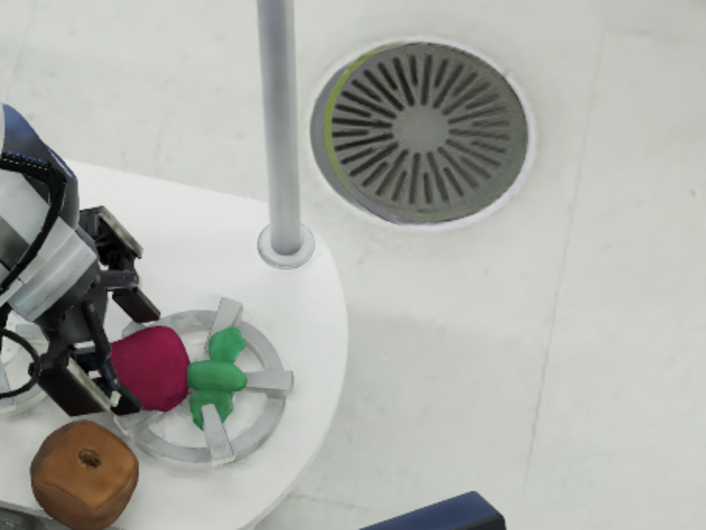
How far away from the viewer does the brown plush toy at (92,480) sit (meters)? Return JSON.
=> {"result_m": 1.60}
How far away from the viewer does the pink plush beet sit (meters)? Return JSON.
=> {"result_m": 1.64}
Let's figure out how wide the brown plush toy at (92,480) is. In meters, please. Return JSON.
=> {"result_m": 0.08}
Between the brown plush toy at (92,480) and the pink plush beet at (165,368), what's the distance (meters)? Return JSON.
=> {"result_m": 0.11}
